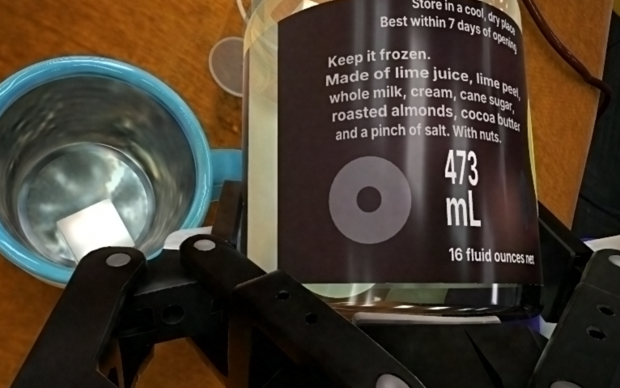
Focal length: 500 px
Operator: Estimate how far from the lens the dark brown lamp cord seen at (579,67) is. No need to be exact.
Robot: Approximately 17 in
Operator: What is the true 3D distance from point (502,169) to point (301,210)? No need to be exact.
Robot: Approximately 2 in
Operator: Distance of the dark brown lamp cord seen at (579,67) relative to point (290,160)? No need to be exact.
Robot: Approximately 16 in
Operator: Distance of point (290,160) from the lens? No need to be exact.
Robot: Approximately 5 in
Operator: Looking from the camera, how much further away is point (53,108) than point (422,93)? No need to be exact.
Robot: Approximately 3 in
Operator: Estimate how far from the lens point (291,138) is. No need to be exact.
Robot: Approximately 5 in
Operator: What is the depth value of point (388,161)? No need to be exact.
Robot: Approximately 4 in
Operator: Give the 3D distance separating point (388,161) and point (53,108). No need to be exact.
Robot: Approximately 6 in
